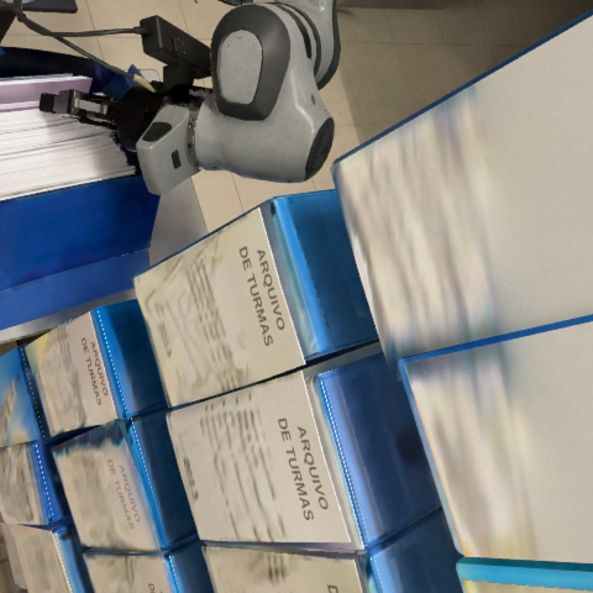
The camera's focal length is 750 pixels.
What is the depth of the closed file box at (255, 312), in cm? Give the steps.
True size ≈ 12.9 cm
Opposite edges: (229, 221), (274, 375)
Size in pixels = √((274 - 229)² + (375 - 221)²) = 160 px
Distance = focal length × true size / size in pixels = 750 × 12.9 / 160 = 60.5 cm
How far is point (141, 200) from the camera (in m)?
0.953
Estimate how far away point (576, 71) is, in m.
0.363
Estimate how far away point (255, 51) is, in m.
0.723
